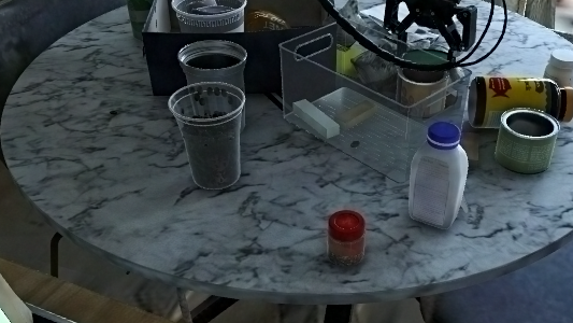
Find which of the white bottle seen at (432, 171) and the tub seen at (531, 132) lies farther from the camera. The farther one is the tub.
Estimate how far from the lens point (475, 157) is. About 93.2 cm.
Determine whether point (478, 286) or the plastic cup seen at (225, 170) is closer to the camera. The plastic cup seen at (225, 170), by the look of it.
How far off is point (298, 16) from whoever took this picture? Depth: 133.7 cm.
